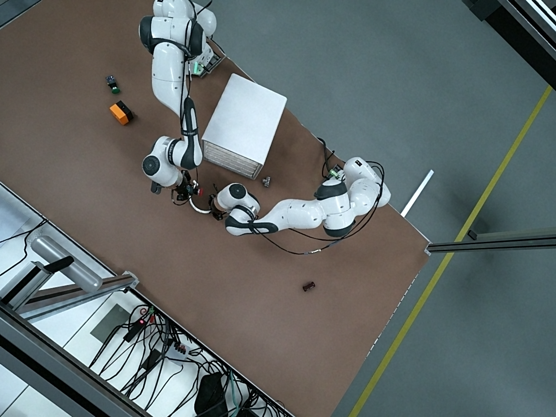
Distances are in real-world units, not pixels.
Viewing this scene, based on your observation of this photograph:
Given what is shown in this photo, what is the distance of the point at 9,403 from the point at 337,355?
1.445 metres

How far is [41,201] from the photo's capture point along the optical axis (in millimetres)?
1476

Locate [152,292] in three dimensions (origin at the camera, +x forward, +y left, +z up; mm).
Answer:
(1532, 581, -386)

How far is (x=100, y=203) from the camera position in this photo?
1.535 metres

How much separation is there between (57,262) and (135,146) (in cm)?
122.3

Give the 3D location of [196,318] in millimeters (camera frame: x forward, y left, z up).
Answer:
(1563, 382, -517)

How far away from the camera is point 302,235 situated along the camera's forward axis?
1.760 m

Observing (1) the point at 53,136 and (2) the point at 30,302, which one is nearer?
(2) the point at 30,302

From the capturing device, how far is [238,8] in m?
2.727

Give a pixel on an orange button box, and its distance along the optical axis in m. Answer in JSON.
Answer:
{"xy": [117, 110], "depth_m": 1.543}

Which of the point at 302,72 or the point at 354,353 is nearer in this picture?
the point at 354,353

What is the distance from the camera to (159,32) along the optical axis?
1088 mm

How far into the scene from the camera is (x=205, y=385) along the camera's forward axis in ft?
4.995

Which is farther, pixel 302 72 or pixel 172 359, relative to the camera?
pixel 302 72

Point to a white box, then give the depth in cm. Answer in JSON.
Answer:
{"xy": [239, 116], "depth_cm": 146.0}

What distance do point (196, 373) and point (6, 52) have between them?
1727 millimetres

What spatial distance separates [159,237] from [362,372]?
1.883 m

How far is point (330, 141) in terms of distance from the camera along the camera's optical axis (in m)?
2.750

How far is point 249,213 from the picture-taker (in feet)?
4.509
